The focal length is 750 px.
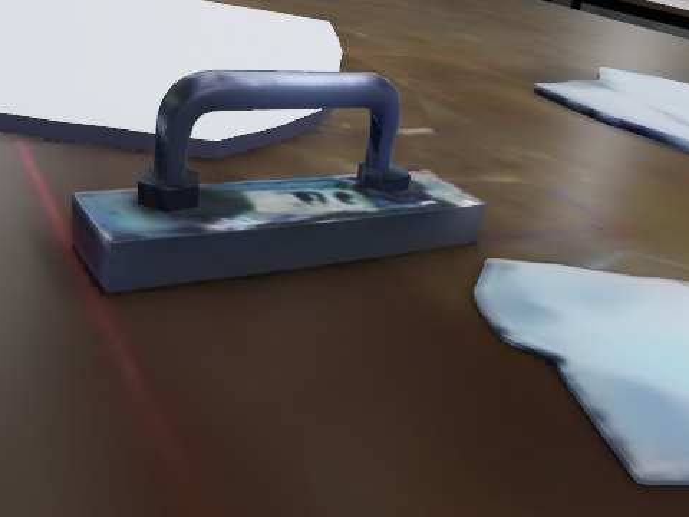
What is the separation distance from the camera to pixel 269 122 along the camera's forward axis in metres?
0.487

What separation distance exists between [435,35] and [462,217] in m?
0.766

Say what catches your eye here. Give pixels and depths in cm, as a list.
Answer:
- metal weight [116, 246]: 27.7 cm

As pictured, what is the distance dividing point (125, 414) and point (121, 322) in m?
0.052

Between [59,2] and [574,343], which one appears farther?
[59,2]

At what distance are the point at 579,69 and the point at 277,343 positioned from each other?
0.850m

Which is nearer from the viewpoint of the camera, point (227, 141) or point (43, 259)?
point (43, 259)

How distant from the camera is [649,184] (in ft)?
1.780

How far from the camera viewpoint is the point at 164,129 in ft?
0.977

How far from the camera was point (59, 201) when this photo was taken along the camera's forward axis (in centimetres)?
35.4

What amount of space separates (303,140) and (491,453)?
314mm

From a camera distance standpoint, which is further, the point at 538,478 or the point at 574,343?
the point at 574,343

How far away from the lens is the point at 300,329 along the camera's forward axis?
11.16 inches

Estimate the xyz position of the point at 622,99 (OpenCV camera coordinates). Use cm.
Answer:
(29.4, -16.8, 78.9)

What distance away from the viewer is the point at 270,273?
32.1cm

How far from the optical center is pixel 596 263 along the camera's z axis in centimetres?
38.9

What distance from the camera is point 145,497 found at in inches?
7.71

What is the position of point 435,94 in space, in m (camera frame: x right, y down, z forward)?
(0.086, -0.155, 0.708)
